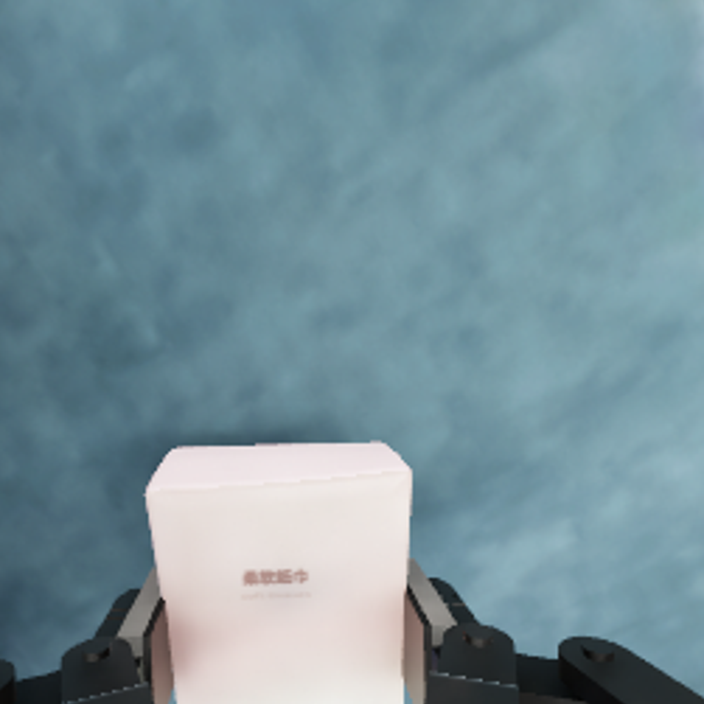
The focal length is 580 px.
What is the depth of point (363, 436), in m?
0.171
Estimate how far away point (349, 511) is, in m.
0.119
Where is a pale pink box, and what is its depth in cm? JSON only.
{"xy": [298, 624], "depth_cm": 12.6}
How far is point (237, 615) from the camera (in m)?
0.126
